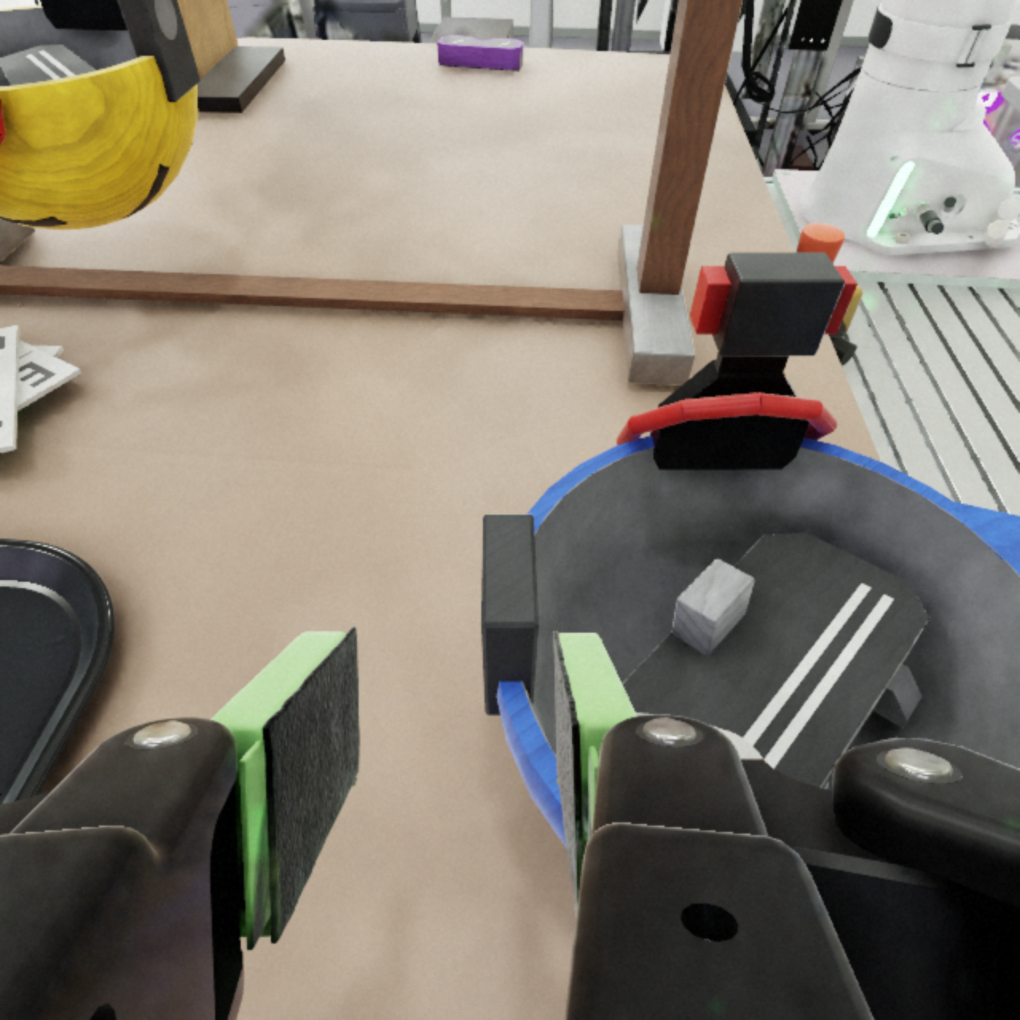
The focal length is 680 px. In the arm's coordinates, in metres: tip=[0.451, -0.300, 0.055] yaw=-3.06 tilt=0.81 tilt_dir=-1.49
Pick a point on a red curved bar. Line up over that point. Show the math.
Red curved bar: at (819, 423)
Spot straight below the gripper: (479, 905)
Offset right in the picture ~ 0.106 m
Offset up in the picture ~ 0.113 m
Picture right, in the arm's axes = (cos(yaw), sin(yaw)) = (cos(-3.06), sin(-3.06)) = (-0.997, -0.082)
Picture up, in the arm's axes = (-sin(yaw), cos(yaw)) = (0.082, -0.997)
Move = offset right * picture right + offset up * picture up = 0.106 * (-0.997, -0.082) + 0.113 * (0.082, -0.997) = (-0.096, -0.121) m
Goal = tip + move = (0.451, -0.300) + (-0.096, -0.121) = (0.355, -0.421) m
Distance to move = sqrt((-0.096)**2 + (-0.121)**2) = 0.154 m
Lined up before moving (within 0.02 m)? 0.154 >= 0.02, so no
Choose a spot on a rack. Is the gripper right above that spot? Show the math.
Rack: at (674, 204)
Spot straight below the gripper: (479, 905)
Offset right in the picture ~ 0.096 m
Offset up in the picture ~ 0.315 m
Picture right, in the arm's axes = (cos(yaw), sin(yaw)) = (cos(-3.06), sin(-3.06)) = (-0.997, -0.082)
Picture up, in the arm's axes = (-sin(yaw), cos(yaw)) = (0.082, -0.997)
Move = offset right * picture right + offset up * picture up = 0.096 * (-0.997, -0.082) + 0.315 * (0.082, -0.997) = (-0.070, -0.322) m
Goal = tip + move = (0.451, -0.300) + (-0.070, -0.322) = (0.381, -0.622) m
Distance to move = sqrt((-0.070)**2 + (-0.322)**2) = 0.330 m
Lined up (within 0.02 m)? 0.330 >= 0.02, so no
